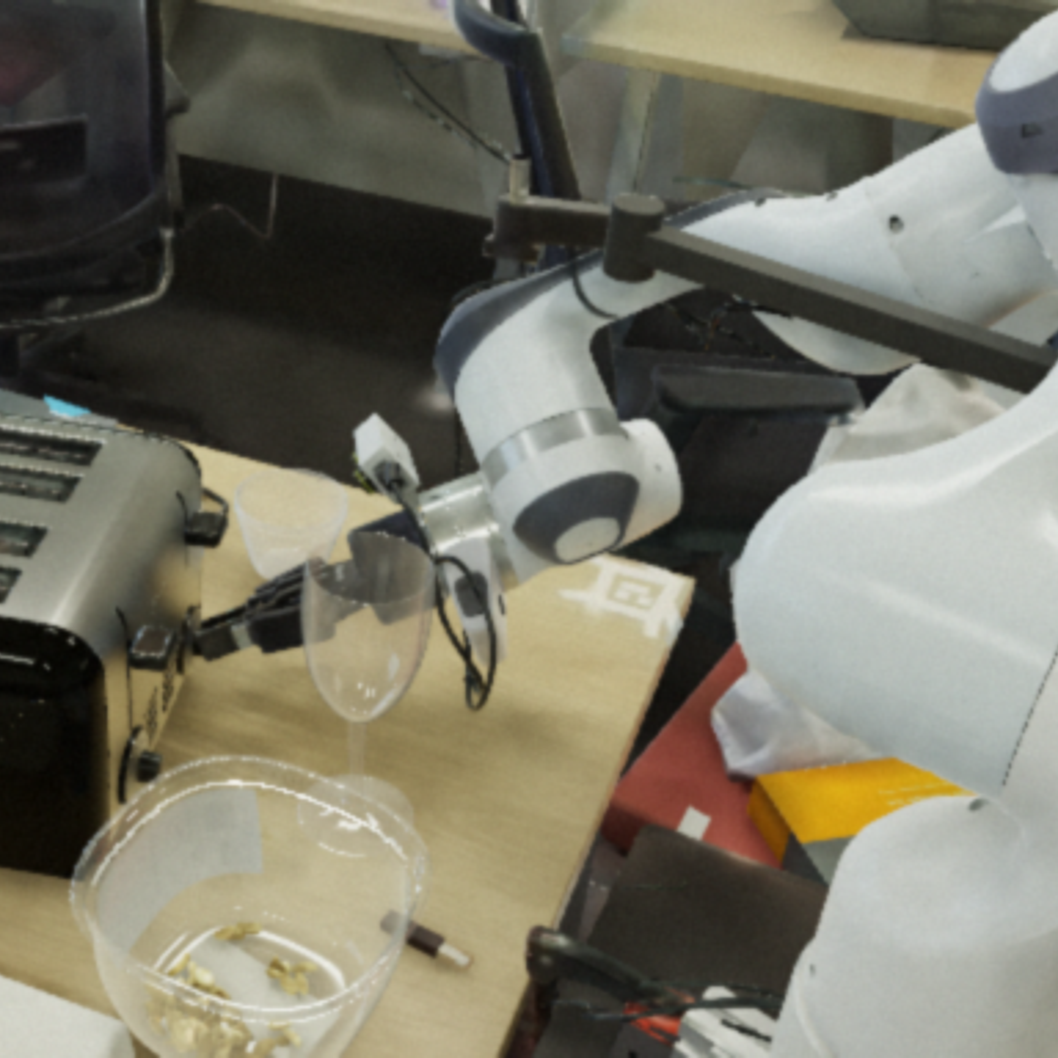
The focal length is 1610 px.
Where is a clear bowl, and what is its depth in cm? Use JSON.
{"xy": [312, 855], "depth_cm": 99.2}
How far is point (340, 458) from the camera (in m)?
2.964
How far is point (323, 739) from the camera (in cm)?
116.2
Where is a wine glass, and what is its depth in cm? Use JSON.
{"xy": [356, 624], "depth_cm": 96.0}
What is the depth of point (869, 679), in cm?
60.3
